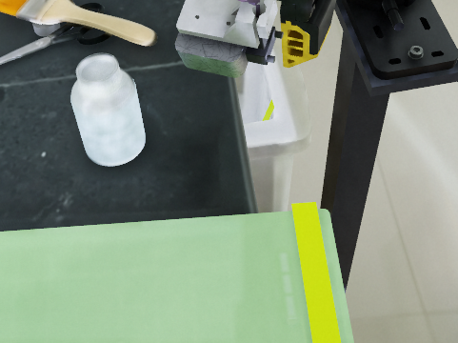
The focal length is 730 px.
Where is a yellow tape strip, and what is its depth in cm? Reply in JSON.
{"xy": [313, 252], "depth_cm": 51.7}
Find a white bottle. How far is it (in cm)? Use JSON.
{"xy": [104, 106], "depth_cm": 53.5}
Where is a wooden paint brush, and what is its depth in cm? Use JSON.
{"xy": [54, 11], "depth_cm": 67.7}
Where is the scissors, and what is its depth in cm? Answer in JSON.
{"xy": [17, 54], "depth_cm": 66.7}
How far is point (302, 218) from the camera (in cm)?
53.4
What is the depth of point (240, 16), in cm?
40.0
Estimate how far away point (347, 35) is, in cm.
64.1
